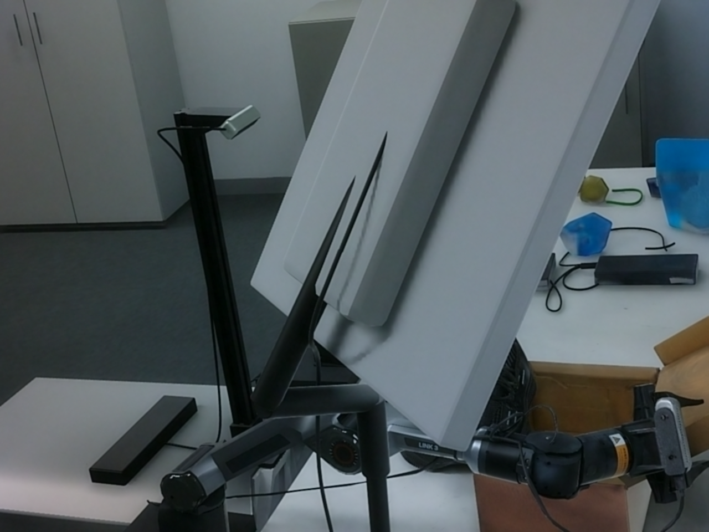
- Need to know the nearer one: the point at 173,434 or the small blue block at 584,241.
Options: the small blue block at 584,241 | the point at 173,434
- the point at 173,434
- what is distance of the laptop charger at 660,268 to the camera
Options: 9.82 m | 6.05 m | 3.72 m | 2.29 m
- 2.29 m
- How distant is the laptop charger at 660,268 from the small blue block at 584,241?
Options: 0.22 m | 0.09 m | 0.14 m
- 0.22 m
